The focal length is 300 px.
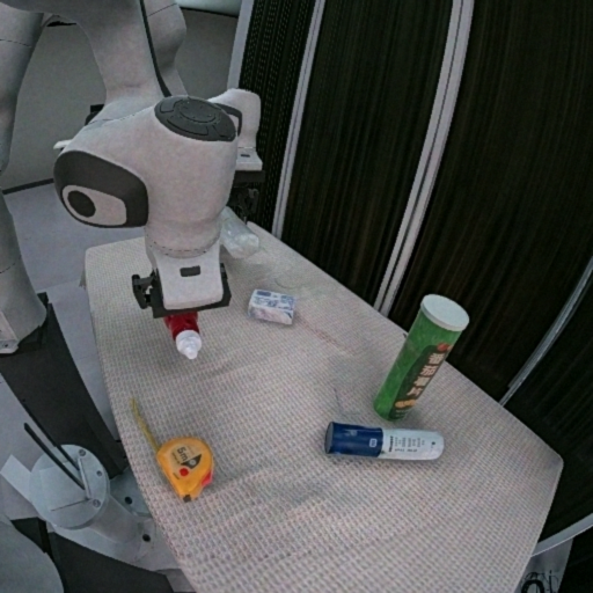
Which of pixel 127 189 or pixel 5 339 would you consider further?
pixel 5 339

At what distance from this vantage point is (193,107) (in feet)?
0.662

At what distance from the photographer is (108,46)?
18.0 centimetres

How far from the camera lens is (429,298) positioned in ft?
1.244

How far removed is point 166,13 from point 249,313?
59.4 centimetres

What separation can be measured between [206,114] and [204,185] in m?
0.061

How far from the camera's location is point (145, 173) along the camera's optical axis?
0.207 m

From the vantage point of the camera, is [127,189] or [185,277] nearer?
[127,189]

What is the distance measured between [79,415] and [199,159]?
703 mm

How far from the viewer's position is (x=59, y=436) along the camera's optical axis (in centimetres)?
55.7

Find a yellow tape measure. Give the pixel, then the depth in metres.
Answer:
(187, 453), 0.317 metres

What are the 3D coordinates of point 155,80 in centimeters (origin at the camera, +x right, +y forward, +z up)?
(-15.0, 24.1, 23.1)

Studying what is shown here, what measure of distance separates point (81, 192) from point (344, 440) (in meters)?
0.405

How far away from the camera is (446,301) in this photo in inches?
14.99

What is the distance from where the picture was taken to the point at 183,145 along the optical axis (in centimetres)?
18.9

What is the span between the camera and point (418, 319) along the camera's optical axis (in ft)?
1.221

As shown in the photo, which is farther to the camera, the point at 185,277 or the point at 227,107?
the point at 227,107

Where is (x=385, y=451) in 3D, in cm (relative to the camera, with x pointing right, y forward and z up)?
(12.1, 36.5, -21.2)
